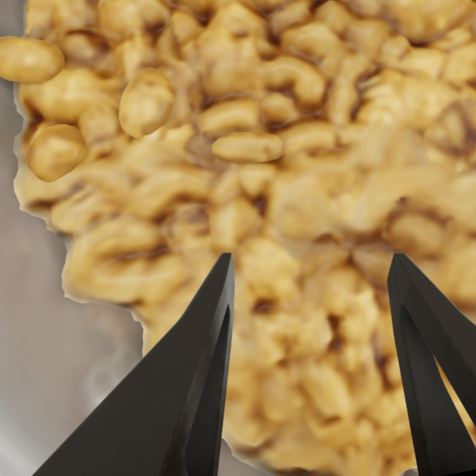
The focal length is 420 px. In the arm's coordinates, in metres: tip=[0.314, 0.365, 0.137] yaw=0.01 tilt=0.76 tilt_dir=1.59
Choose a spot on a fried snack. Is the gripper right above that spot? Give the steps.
Fried snack: at (227, 149)
Where the gripper would land: (301, 248)
Gap right in the image ≈ -0.036 m
Gap up in the image ≈ 0.047 m
Image right, in the arm's axes = (cos(yaw), sin(yaw)) = (cos(0.01), sin(0.01)) = (1.000, 0.010)
Image up, in the arm's axes = (-sin(yaw), cos(yaw)) = (-0.010, 1.000)
Move = gap right · image right + gap up · image up = -0.036 · (1.000, 0.010) + 0.047 · (-0.010, 1.000) = (-0.036, 0.047) m
New position = tip + move = (0.314, 0.365) + (-0.036, 0.047) = (0.278, 0.412) m
Distance to move = √((-0.036)² + 0.047²) = 0.059 m
Lined up (within 0.02 m)? 0.059 ≥ 0.02, so no
